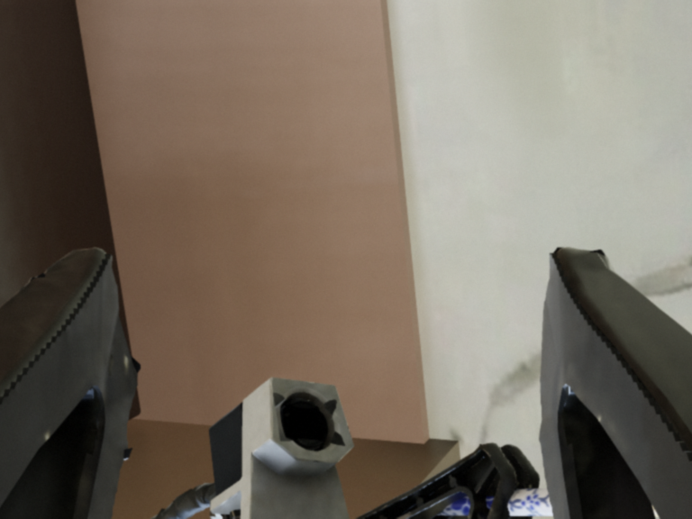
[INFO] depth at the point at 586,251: 0.10m
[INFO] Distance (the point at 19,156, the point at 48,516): 0.77m
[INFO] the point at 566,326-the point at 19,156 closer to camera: the point at 566,326
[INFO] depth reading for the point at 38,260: 0.85m
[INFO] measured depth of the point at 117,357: 0.11m
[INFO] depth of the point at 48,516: 0.10m
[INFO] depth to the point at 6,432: 0.08m
